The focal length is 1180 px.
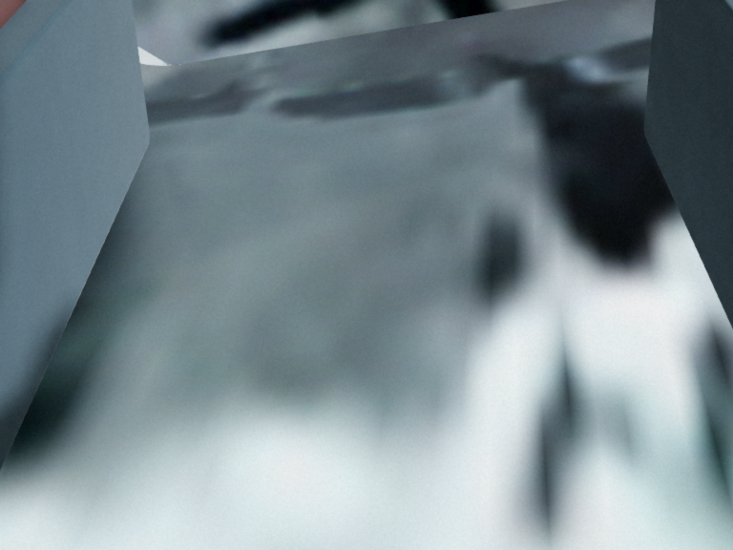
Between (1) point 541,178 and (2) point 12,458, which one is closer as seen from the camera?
(2) point 12,458

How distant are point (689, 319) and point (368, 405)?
0.111 ft

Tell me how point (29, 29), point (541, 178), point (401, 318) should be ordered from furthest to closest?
point (541, 178)
point (401, 318)
point (29, 29)

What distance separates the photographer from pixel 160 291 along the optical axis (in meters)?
0.13

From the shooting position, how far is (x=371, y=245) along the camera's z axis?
137 mm

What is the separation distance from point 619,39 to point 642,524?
104mm

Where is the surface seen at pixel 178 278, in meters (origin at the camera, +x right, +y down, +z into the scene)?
(-0.022, 0.000, 0.136)

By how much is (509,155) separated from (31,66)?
86 millimetres

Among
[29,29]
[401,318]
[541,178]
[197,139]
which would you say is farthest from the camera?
[197,139]

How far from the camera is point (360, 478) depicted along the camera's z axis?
0.10 m

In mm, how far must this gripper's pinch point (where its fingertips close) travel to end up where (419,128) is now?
55

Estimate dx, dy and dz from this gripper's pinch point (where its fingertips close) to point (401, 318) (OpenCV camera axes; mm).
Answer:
(1, 27, 16)

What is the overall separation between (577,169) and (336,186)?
1.21 inches

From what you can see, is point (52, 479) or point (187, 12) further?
point (187, 12)

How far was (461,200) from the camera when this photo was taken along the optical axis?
0.14 metres

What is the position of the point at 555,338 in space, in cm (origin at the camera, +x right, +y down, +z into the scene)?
(1.9, 0.6, 11.7)

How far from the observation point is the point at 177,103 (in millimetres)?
181

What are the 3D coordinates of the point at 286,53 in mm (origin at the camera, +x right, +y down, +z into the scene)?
(-13, -36, 193)

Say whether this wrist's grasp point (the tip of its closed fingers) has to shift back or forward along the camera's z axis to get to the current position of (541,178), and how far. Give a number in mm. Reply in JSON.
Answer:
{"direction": "forward", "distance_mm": 39}

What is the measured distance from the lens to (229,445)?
109mm

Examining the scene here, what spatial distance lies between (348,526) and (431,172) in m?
0.06

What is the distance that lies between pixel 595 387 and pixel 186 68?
4.22 inches

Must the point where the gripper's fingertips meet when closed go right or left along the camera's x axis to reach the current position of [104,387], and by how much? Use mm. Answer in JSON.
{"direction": "left", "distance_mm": 29}

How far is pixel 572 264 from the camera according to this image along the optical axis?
129mm

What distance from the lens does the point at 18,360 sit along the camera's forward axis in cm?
7.3

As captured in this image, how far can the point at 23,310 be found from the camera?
7.4 centimetres

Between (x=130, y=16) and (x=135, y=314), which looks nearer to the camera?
(x=130, y=16)
